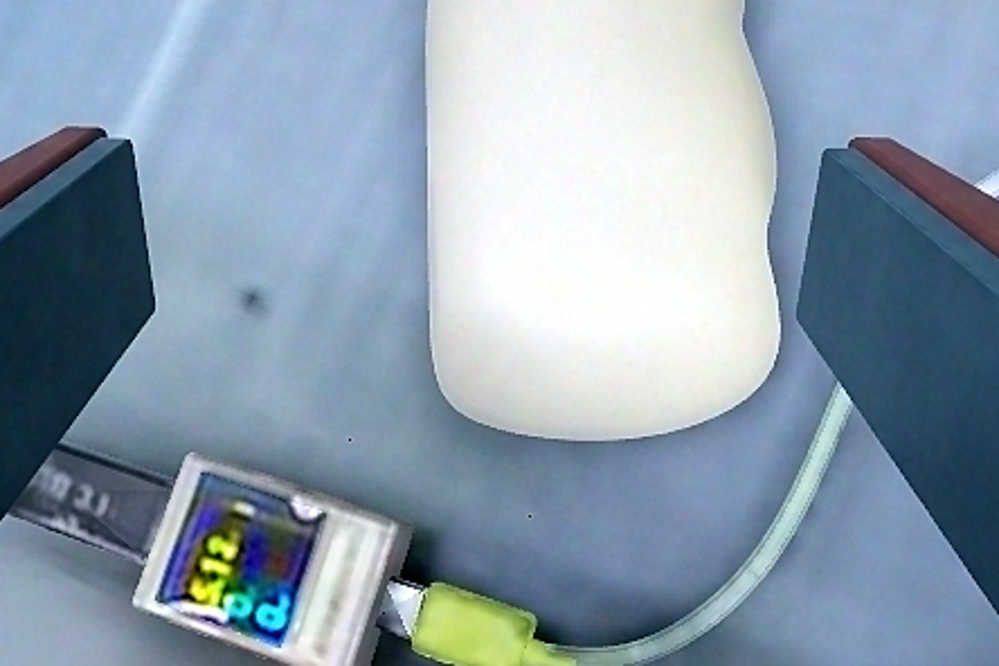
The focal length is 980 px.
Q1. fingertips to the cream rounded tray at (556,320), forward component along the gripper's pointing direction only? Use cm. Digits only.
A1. 2.9

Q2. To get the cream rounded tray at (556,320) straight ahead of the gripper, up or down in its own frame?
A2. down

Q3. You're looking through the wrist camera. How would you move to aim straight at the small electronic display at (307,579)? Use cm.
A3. left by 2.7; down by 6.7

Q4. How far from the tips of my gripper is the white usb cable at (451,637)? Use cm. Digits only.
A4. 7.4

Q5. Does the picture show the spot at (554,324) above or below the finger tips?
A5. below

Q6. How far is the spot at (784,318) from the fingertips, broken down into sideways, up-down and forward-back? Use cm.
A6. right by 5.1; down by 3.3; forward by 4.0

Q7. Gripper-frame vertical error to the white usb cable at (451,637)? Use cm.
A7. down by 7.3

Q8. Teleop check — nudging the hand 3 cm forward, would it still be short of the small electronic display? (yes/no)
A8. no

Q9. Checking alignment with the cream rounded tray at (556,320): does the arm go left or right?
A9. right

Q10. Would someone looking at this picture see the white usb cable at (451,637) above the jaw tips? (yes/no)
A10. no

